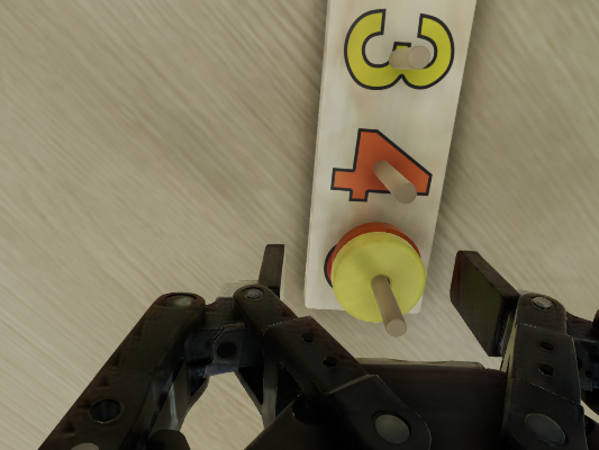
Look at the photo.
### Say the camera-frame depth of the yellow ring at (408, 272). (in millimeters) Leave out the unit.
166

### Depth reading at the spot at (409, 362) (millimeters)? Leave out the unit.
96

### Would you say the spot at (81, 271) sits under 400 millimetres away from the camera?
yes

